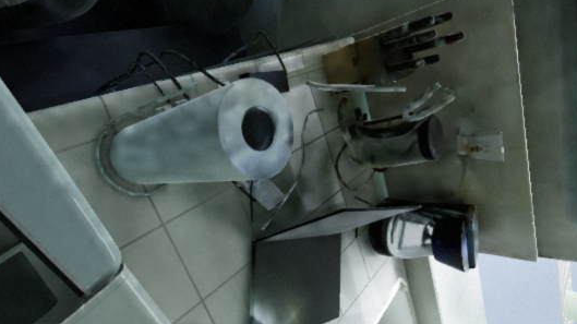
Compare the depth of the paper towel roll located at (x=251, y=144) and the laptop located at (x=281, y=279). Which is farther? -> the laptop
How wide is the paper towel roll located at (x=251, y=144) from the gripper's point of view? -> 8.6cm
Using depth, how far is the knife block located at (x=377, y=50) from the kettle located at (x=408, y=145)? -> 22.8cm
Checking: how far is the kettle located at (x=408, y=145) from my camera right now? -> 74.5cm
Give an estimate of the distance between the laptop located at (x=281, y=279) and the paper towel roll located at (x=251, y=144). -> 43.0cm
